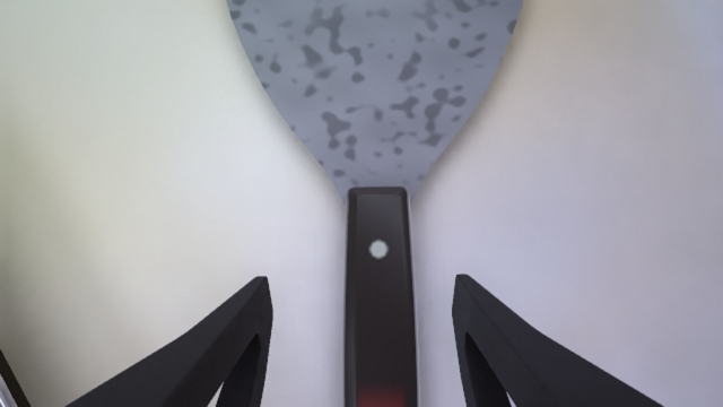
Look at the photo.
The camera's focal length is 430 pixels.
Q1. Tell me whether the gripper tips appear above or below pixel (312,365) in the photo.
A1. In the photo, the gripper tips are above pixel (312,365).

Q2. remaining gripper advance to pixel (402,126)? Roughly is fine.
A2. Pixel (402,126) is 0.06 m ahead.

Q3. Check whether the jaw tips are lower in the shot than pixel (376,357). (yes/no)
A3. No.

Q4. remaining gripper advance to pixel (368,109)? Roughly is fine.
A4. Pixel (368,109) is 0.07 m ahead.

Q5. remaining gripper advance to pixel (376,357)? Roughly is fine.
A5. Pixel (376,357) is 0.01 m ahead.

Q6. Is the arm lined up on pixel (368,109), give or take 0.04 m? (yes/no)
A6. Yes

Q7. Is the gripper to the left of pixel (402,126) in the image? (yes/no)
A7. Yes

